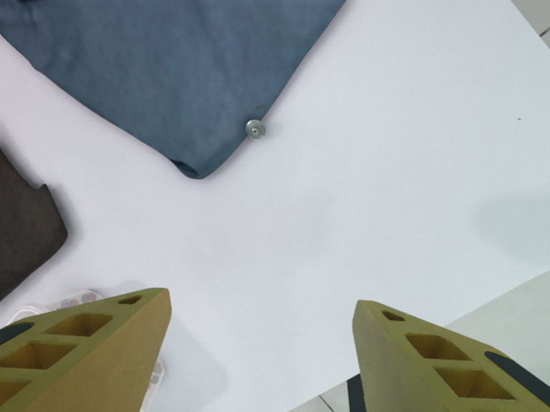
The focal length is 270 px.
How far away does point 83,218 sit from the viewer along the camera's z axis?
1.057 feet

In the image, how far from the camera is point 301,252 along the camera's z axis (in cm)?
27.9

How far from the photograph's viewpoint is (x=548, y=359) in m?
0.561

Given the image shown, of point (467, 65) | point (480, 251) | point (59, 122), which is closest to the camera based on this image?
point (467, 65)

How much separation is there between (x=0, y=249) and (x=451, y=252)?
0.509 metres

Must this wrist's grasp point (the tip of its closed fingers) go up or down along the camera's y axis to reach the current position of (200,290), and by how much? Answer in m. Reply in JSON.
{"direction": "down", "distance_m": 0.064}

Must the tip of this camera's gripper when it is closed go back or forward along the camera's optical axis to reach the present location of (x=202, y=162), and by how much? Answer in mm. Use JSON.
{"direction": "forward", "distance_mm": 170}

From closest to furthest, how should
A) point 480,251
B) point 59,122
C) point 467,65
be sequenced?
point 467,65 → point 480,251 → point 59,122

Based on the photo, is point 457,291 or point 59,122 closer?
point 457,291

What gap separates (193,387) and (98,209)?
0.829 ft

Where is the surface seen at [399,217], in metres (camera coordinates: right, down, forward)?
(0.119, 0.011, 0.254)

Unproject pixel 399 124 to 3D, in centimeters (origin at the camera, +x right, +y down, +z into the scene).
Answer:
(11.2, -7.3, 23.8)

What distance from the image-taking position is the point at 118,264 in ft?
1.069

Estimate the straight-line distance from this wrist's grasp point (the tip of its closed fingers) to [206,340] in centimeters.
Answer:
27.5

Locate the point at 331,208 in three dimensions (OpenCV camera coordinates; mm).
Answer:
(56, 2, 264)

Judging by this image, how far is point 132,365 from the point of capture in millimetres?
73

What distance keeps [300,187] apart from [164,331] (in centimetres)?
19.5

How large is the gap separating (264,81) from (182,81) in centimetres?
7.7

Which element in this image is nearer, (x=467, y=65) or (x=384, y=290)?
(x=467, y=65)

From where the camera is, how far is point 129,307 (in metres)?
0.075

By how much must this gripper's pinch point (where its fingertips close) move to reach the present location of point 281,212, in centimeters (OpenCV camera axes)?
(1.2, -2.8, 18.1)

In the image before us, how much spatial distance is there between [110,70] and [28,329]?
0.278 meters

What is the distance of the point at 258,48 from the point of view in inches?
9.21

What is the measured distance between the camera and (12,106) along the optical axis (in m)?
0.310

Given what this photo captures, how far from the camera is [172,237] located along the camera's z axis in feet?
0.998

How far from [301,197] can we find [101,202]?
0.235 meters
